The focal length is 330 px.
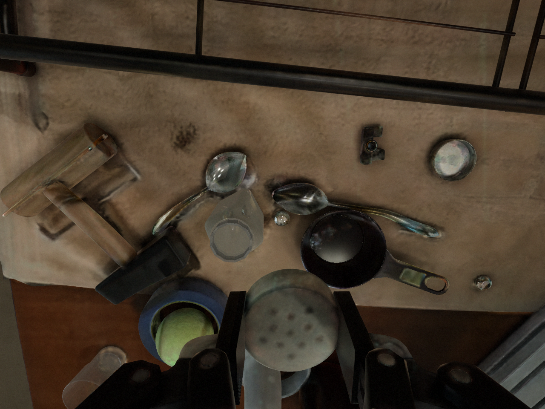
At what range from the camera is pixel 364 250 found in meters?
0.37

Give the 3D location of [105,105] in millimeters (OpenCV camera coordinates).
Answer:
(-174, -104, 341)

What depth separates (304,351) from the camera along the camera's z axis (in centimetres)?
13.2

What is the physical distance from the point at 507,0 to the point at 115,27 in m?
0.39

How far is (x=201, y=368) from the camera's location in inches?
3.64

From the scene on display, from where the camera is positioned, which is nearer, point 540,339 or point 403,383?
point 403,383

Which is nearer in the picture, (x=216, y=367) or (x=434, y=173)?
(x=216, y=367)

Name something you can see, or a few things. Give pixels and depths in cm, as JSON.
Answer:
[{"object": "black rectangular block", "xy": [149, 265], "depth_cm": 34.5}, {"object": "metal utensil", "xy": [221, 176], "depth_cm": 35.6}, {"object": "translucent container", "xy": [236, 234], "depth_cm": 27.6}, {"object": "metal spoon", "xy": [299, 204], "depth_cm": 36.5}, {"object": "dark wire rack", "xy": [70, 52], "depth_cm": 19.1}, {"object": "dark measuring scoop", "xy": [328, 241], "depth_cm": 37.5}]

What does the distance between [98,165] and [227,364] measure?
0.987ft

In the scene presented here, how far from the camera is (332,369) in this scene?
16.08 inches

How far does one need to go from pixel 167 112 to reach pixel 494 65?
0.34 meters

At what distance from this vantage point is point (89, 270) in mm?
384

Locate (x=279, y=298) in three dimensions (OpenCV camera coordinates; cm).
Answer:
(0.3, 3.6, 12.5)

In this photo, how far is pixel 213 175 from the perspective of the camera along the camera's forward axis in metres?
0.35

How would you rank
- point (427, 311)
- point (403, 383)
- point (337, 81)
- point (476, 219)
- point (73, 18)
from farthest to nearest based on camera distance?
1. point (427, 311)
2. point (476, 219)
3. point (73, 18)
4. point (337, 81)
5. point (403, 383)

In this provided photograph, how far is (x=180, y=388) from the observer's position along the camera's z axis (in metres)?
0.09

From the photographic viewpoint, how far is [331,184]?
0.36m

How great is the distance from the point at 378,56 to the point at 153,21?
228 mm
